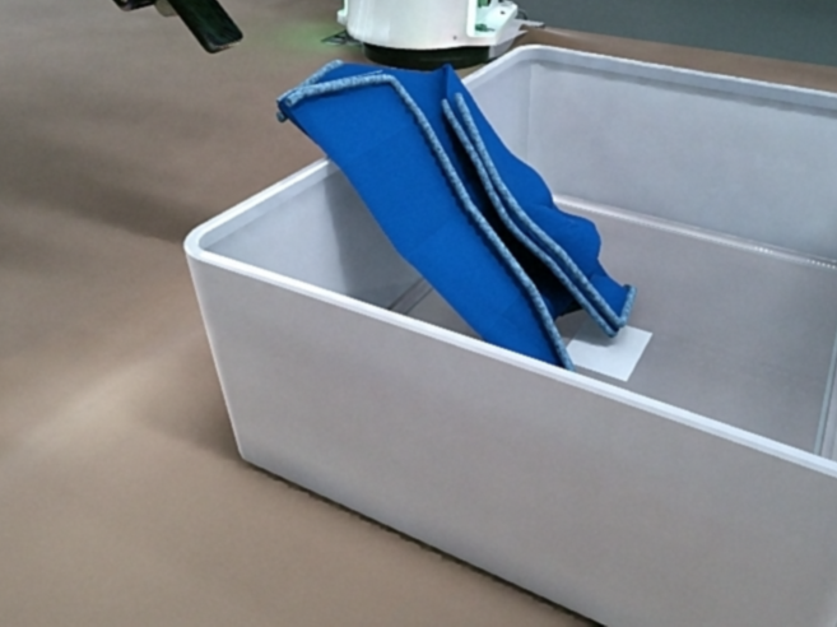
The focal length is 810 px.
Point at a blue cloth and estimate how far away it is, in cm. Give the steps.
Position in the image: (520, 284)
Edges: (336, 61), (565, 314)
Size in the image = √((565 − 336)² + (314 − 61)²) = 341 px
True size ≈ 17.0 cm
Depth = focal length × true size ÷ size in the image = 810 × 17.0 ÷ 341 = 40.4 cm
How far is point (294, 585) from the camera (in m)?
0.286
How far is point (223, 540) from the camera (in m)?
0.302
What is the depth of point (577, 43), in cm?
92.3
